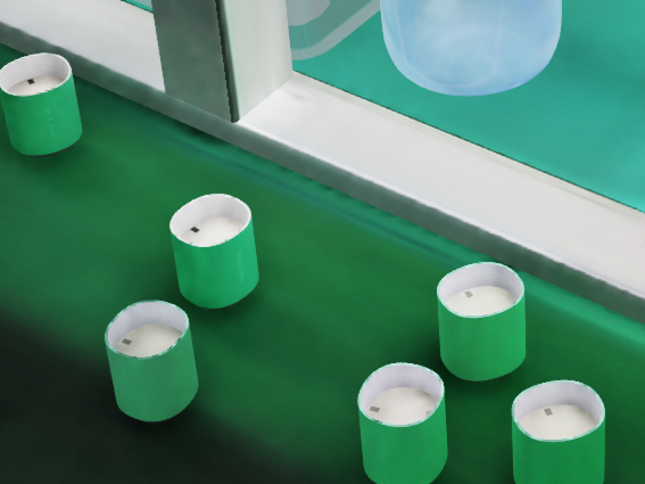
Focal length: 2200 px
Who is nearer to the camera, the green cylinder located at (555, 410) or the surface at (23, 226)?
the green cylinder located at (555, 410)
Distance of the surface at (238, 39) from the lens in inches?
35.1 inches
please estimate depth for the surface at (408, 211)
Measure in inches.
34.3 inches
I want to know how far the surface at (42, 319) is from the camera. Measure in inches.
33.4 inches
